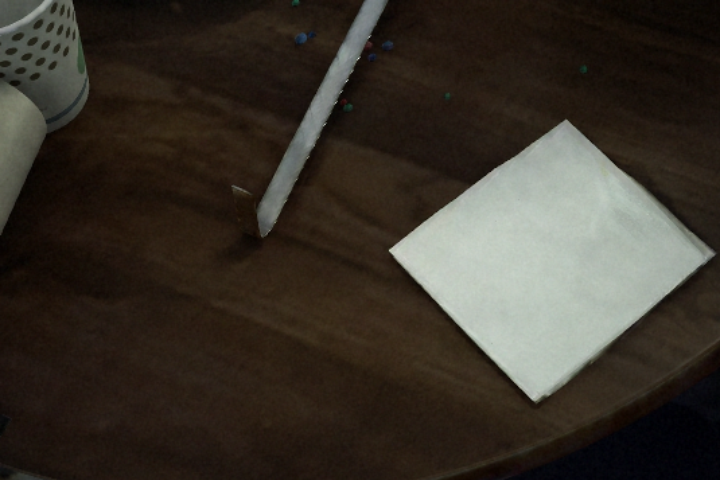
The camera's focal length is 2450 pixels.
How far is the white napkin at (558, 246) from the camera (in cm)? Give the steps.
True span ~ 12.3 cm
Edges: (465, 332), (632, 178)
Span in the image = sqrt((632 - 465)**2 + (332 - 178)**2) = 227 px
Depth = focal length * true span / span in the image = 2450 * 12.3 / 227 = 132.8 cm
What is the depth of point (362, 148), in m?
1.34
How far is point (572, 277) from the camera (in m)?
1.27
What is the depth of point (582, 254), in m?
1.28
